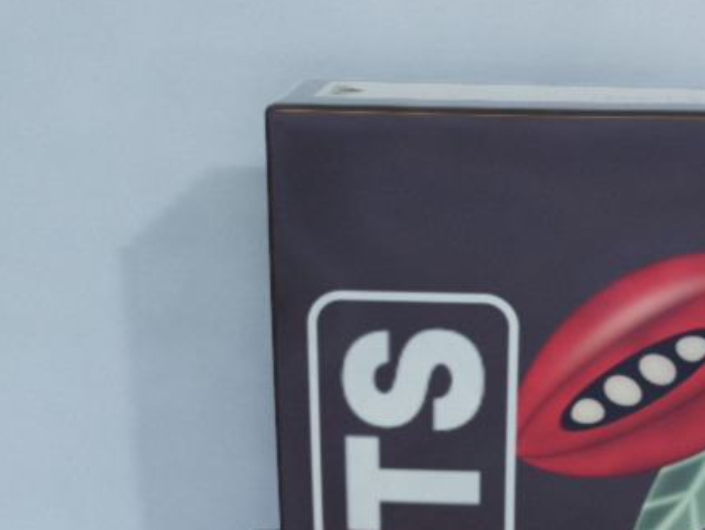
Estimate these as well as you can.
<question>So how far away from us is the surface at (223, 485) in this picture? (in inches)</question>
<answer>8.6 inches</answer>
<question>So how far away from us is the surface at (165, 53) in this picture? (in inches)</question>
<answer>8.0 inches</answer>
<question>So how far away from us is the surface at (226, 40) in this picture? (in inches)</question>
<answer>7.9 inches</answer>
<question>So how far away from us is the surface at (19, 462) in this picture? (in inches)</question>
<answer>8.7 inches</answer>
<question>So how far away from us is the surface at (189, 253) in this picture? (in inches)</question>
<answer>8.2 inches</answer>
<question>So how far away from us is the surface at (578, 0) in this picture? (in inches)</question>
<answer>7.6 inches</answer>
